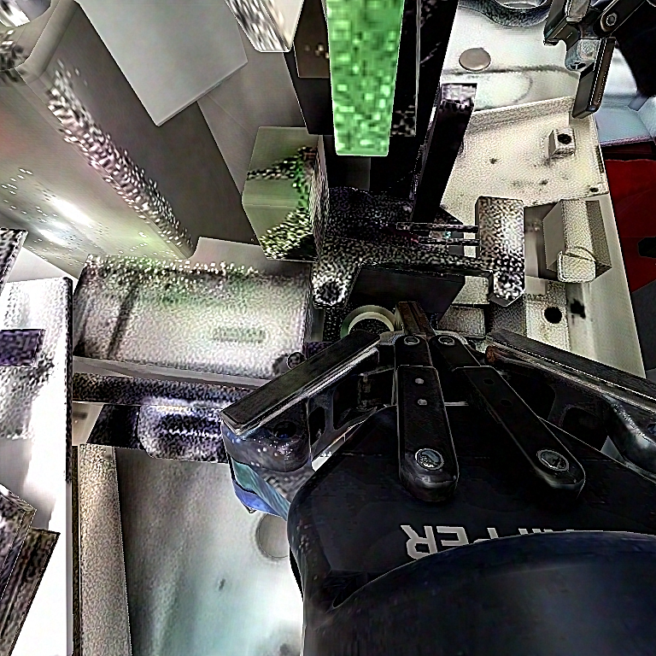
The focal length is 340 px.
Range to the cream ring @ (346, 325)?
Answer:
0.185 m
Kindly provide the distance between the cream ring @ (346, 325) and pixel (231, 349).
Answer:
0.070 m
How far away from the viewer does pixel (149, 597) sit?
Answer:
0.205 m
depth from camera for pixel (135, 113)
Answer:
0.107 m
